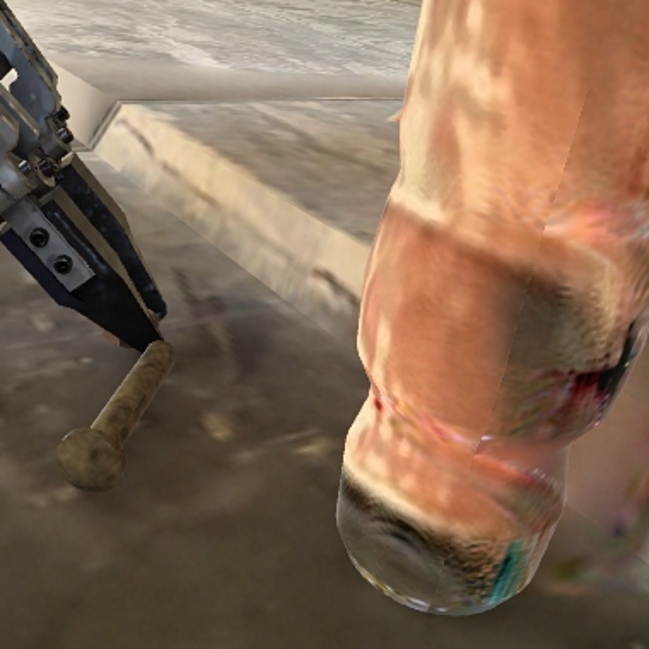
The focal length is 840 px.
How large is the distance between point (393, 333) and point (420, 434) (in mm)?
23

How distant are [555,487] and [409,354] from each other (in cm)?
4.8

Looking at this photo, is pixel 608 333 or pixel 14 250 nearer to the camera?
pixel 608 333

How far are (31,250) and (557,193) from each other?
15.5 cm

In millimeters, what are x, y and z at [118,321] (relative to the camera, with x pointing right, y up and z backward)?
(-63, 1, -255)

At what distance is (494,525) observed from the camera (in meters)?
0.171

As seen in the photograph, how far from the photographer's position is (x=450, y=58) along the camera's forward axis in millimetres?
139

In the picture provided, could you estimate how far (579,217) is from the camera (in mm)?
139

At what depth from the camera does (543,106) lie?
0.431 ft

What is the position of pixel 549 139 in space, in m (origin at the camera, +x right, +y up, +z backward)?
(0.035, 0.029, -0.133)

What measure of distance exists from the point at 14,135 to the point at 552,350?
14.1cm

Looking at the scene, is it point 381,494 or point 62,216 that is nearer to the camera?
point 381,494

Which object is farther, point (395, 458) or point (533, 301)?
point (395, 458)

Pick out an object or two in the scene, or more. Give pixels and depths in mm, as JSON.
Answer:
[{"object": "rusty bolt", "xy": [82, 450], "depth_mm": 196}]

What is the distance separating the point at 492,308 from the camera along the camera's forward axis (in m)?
0.146

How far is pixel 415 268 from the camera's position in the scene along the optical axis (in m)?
0.153

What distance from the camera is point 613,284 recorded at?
0.146m

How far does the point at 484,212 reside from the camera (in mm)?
143
